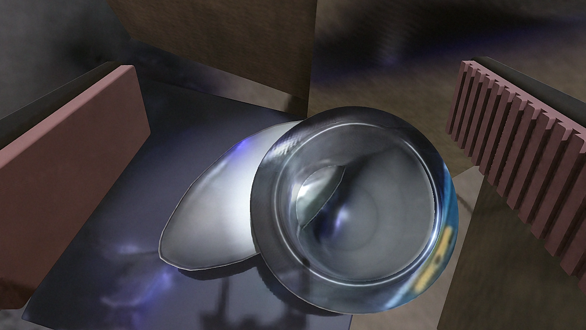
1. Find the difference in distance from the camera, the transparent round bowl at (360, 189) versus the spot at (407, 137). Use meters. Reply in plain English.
0.101m more distance.
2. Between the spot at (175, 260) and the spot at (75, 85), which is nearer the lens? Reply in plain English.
Closer: the spot at (75, 85)
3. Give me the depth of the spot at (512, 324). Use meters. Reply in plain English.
0.626m or so.
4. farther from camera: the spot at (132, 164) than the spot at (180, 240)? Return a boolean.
true
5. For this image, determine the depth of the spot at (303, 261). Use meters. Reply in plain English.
It's roughly 0.408m from the lens.
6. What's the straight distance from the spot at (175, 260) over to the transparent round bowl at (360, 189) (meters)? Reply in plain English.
Somewhere around 0.290m.
